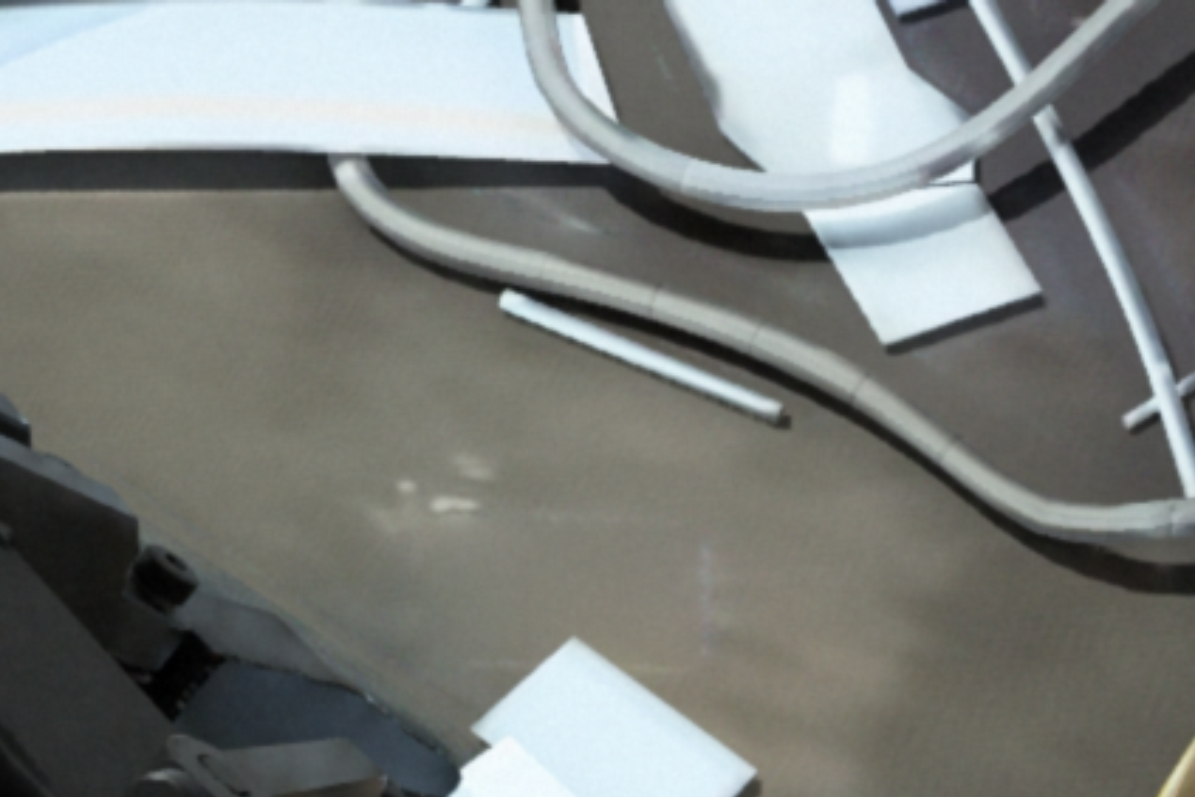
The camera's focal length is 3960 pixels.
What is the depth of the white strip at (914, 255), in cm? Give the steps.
Real size ≈ 2.3 cm
Opposite edges: (844, 279), (1002, 227)
Size in pixels = sqrt((1002 - 844)^2 + (279 - 227)^2) = 166 px
Distance from the camera = focal length * real size / size in pixels = 3960 * 2.3 / 166 = 54.9 cm
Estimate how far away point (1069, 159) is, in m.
0.535
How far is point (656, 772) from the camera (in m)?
0.484
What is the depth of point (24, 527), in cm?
35.5
